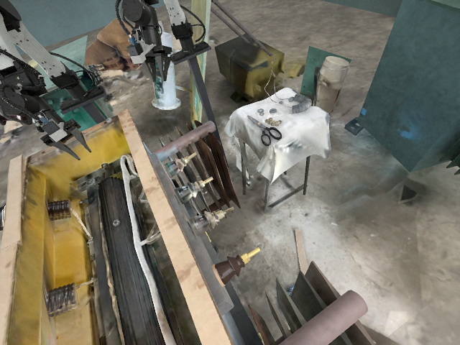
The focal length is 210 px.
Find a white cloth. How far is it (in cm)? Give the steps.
Pixel: (297, 146)
Endpoints: (264, 99), (293, 165)
Apparent span = √((293 - 264)² + (165 - 99)²) = 72 px
True span ≈ 36.7 cm
Distance from the camera = focal length · true span / apparent span = 210 · 36.7 / 72 = 107.0 cm
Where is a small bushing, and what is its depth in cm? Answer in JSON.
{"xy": [169, 169], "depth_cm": 69.1}
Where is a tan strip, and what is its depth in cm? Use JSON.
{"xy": [301, 251], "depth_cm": 131.4}
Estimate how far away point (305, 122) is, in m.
0.95
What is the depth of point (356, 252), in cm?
127.1
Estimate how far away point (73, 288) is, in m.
0.58
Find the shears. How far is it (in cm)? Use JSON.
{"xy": [261, 125], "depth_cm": 97.7}
